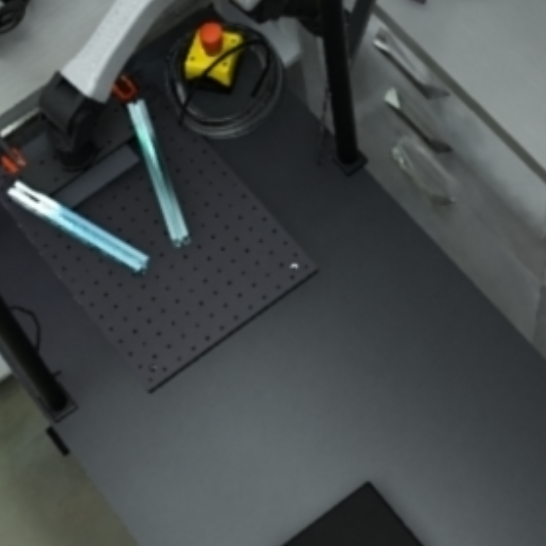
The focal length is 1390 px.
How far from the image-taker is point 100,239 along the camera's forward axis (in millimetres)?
2060

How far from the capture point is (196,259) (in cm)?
205.2

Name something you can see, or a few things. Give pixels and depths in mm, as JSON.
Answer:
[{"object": "black pot", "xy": [8, 2], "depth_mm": 2227}]

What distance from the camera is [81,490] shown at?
9.617 feet

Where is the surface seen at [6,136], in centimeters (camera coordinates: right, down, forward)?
(-46.1, -23.8, 240.3)

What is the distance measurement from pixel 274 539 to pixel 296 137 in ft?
2.055

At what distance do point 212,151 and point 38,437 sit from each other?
110.2 cm

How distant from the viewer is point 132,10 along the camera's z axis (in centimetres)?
197.9

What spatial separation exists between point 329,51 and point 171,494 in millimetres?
634

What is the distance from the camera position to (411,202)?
111.68 inches

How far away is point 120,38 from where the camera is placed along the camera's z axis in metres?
1.985

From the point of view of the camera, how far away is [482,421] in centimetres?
191.7

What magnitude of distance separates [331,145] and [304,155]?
1.73 inches

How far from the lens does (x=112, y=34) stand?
1986mm

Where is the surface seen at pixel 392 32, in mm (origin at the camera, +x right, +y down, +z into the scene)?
(194, -393, 2318)
